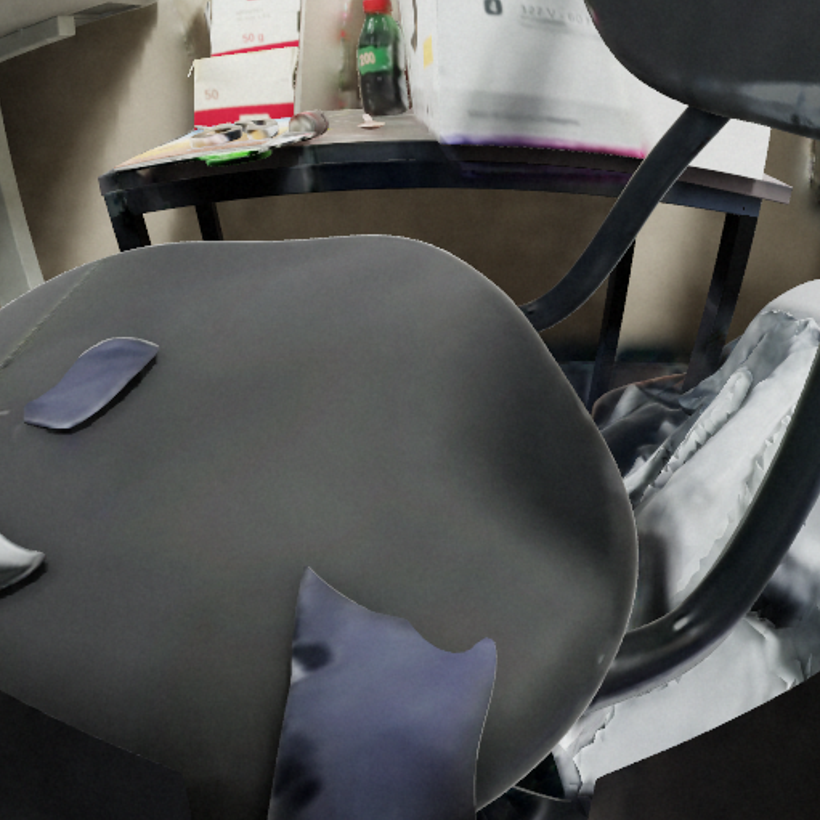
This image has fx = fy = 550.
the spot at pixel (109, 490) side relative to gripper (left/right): Left
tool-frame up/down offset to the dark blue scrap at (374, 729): Up by 0.2cm
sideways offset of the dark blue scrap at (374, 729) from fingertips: Left by 0.4cm
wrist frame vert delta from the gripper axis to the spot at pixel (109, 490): Up by 4.5cm
